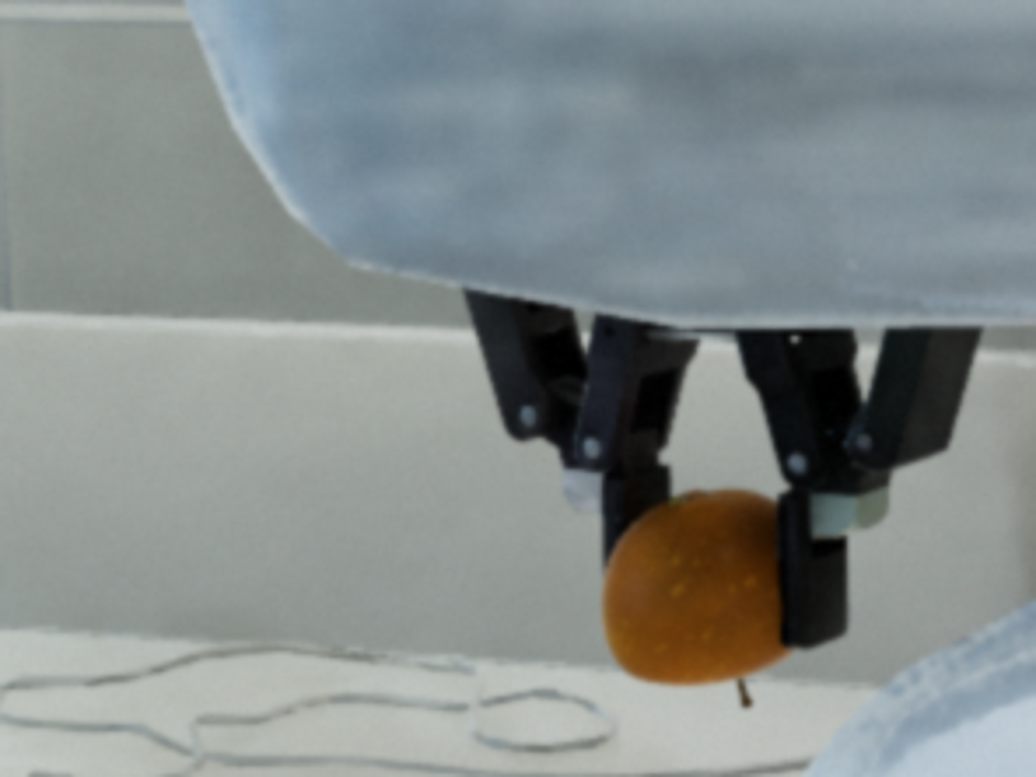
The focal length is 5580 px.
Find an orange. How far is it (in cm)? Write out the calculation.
Position in the image: (659, 624)
Opposite edges: (698, 490), (698, 685)
Span in the image = 685 − 490 = 195 px
True span ≈ 4.6 cm
Distance from the camera = focal length × true span ÷ span in the image = 5580 × 4.6 ÷ 195 = 131.6 cm
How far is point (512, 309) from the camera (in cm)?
133.1
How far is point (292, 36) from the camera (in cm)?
67.4
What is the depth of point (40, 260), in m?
1.84
